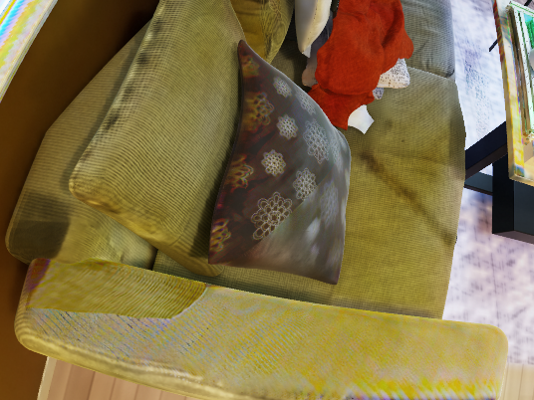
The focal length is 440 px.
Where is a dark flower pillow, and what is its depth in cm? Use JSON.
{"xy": [254, 222], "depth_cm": 80.9}
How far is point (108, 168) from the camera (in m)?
0.67
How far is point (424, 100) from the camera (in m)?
1.30
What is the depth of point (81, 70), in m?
1.11
